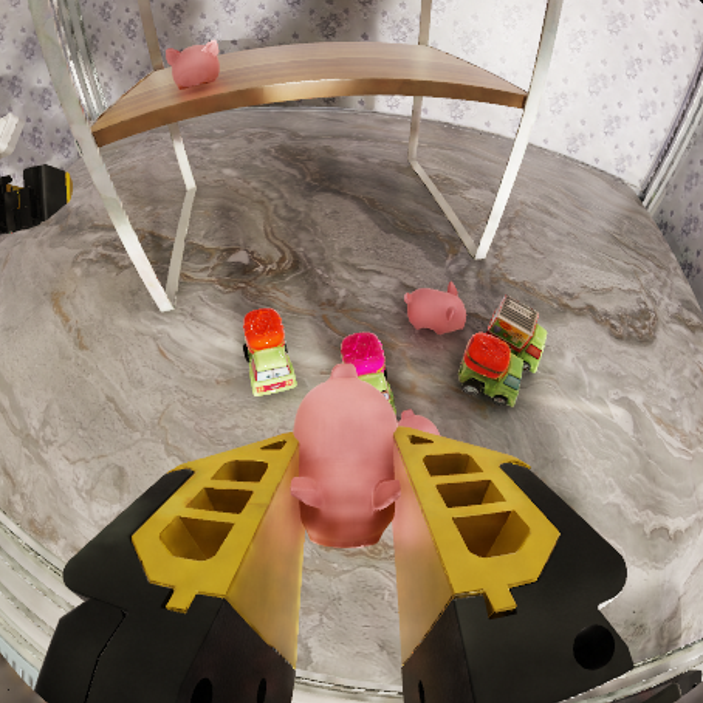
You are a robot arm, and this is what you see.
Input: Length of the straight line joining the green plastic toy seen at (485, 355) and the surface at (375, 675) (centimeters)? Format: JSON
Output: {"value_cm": 20.5}
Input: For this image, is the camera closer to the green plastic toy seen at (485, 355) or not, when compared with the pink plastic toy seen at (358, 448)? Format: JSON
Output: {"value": false}
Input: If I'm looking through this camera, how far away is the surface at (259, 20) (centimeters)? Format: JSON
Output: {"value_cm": 38.6}
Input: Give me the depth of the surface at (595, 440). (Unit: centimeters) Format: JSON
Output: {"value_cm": 21.2}
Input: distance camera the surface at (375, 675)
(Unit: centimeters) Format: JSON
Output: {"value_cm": 13.4}
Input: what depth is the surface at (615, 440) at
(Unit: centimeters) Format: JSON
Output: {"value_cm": 21.2}
